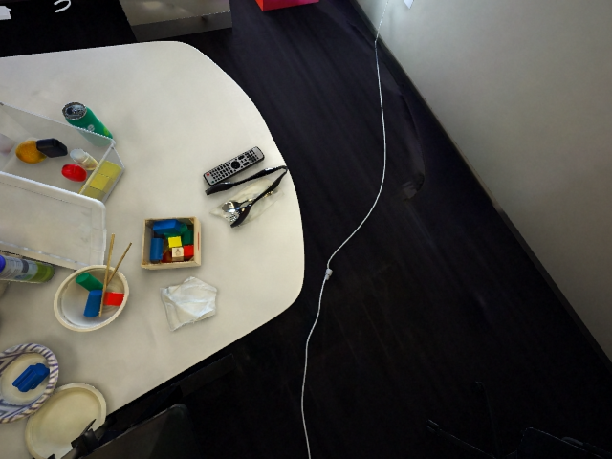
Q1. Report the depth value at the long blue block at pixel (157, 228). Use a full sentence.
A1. From the lens, the long blue block at pixel (157, 228) is about 0.64 m away.

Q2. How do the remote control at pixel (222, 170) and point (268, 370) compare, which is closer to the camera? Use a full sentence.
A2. Of the two, the remote control at pixel (222, 170) and point (268, 370), the one nearest the camera is the remote control at pixel (222, 170).

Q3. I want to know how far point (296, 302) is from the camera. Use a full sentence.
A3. Point (296, 302) has a depth from the camera of 1.43 m.

